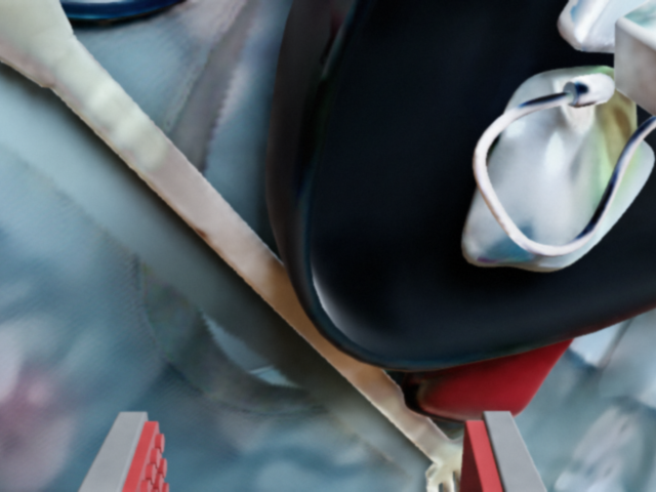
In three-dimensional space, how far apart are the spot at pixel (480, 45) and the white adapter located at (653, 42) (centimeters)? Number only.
5.7
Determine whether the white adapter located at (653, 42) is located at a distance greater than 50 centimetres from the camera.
No.
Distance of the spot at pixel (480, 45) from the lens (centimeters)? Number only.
29.0
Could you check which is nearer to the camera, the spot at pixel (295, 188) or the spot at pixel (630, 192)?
spot at pixel (295, 188)
